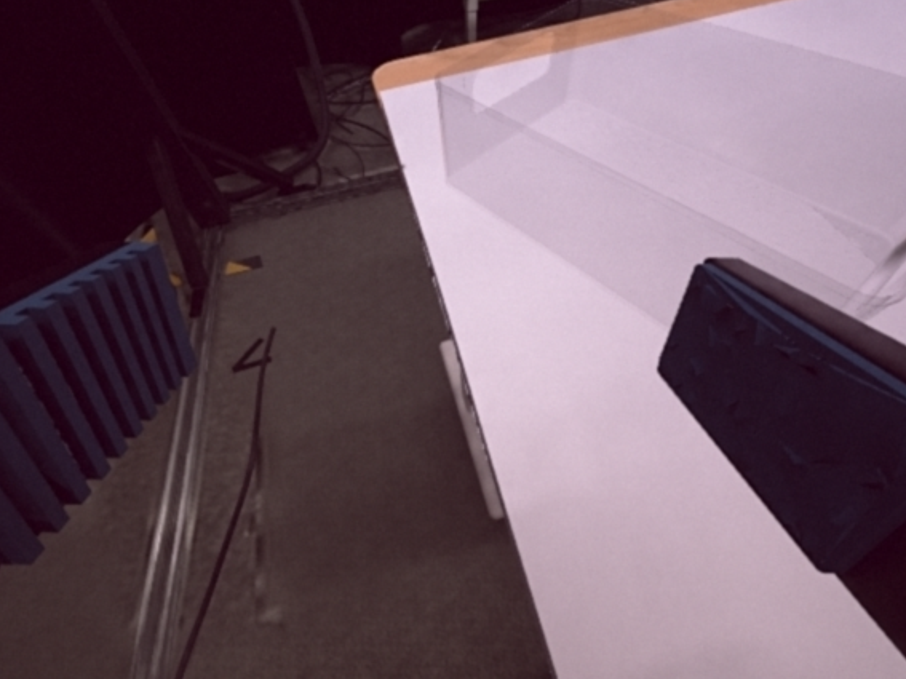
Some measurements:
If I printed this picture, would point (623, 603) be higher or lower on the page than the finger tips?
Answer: In the picture, point (623, 603) appears lower than the finger tips.
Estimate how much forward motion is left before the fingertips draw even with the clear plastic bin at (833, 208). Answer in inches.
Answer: Around 8.0 inches forward.
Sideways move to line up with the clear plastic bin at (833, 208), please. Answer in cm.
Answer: Just about 25.7 centimeters to the right.
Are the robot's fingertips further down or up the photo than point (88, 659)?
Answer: In the photo, the robot's fingertips appear further up.
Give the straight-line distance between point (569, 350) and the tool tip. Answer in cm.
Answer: The gap is 17.7 centimeters.
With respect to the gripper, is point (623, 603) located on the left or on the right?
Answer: My answer: right.
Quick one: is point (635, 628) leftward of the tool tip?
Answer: No
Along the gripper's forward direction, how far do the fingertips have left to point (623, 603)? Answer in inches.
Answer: Point (623, 603): 0.9 inches.
